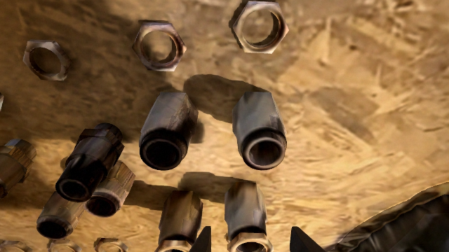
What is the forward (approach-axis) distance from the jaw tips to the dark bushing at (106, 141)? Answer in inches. 1.6 inches
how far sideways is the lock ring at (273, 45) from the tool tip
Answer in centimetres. right: 1.3 centimetres
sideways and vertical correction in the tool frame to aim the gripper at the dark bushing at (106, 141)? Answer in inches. left: 3.2 inches, up: 1.3 inches
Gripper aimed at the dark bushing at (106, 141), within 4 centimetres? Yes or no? no
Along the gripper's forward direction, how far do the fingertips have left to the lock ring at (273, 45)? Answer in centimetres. 4.6 centimetres
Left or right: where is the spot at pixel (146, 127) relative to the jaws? left
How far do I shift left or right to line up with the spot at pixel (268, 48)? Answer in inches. right: 0.4 inches
